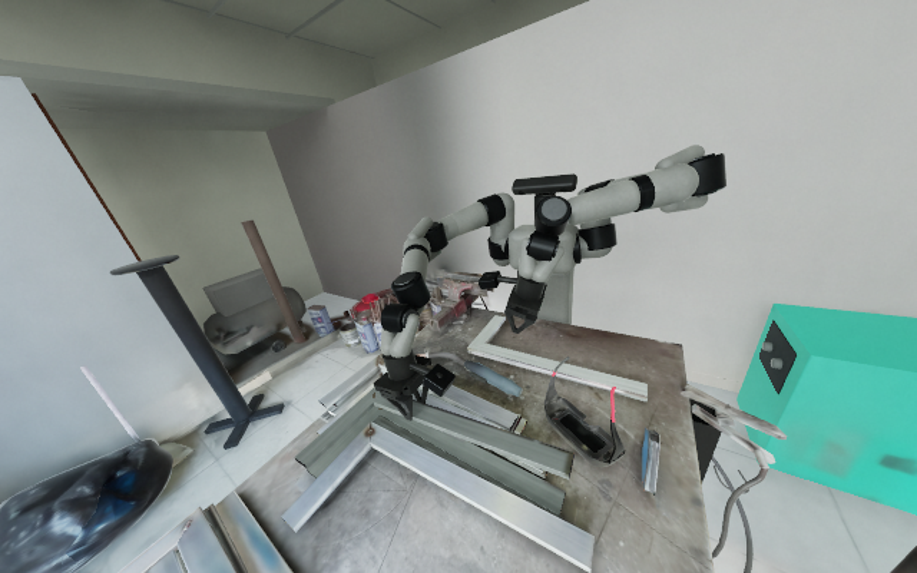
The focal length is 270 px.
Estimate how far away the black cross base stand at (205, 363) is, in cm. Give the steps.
Actual size ≈ 117.8 cm
Opposite edges: (134, 263), (249, 425)
Apparent size = √((249 - 134)² + (425 - 263)²) = 199 px
Distance = focal length × actual size / apparent size = 270 × 117.8 / 199 = 159.8 cm
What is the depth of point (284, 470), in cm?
55.1
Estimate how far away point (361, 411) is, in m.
0.577
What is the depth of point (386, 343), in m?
0.503
